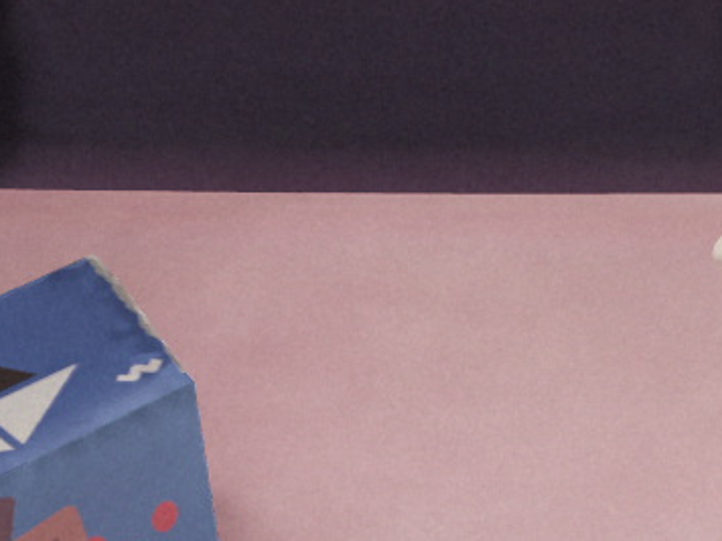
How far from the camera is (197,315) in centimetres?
130.1

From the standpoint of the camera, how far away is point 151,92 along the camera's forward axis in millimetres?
1555

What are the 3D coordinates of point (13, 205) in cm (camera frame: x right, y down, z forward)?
(-6.7, -1.3, 133.3)

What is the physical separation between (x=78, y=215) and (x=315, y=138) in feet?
0.765

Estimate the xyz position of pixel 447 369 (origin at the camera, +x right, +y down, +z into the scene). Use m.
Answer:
(0.016, 0.019, 1.281)

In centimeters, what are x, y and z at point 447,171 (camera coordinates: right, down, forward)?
(2.0, -2.3, 155.5)

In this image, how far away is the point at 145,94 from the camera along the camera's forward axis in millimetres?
1556

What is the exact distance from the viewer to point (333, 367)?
1285mm

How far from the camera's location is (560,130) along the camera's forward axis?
5.067 feet

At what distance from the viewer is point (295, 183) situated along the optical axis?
156.3cm

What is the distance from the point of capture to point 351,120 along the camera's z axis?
1.552 meters

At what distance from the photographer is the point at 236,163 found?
156.3 cm

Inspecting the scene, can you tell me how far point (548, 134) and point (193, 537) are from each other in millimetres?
341

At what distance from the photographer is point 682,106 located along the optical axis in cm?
153.5
